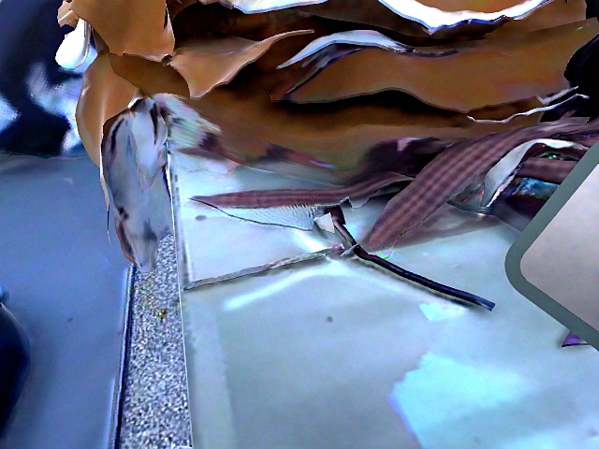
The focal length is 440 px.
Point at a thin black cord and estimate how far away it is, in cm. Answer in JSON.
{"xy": [409, 274], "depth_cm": 35.3}
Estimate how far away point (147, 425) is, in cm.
105.4
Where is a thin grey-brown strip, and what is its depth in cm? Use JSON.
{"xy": [247, 270], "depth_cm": 37.2}
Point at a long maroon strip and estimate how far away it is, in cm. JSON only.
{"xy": [273, 207], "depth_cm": 44.9}
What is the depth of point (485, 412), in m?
0.260
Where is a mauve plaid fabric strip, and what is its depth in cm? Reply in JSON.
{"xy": [461, 157], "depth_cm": 42.2}
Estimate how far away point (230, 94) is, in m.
0.510
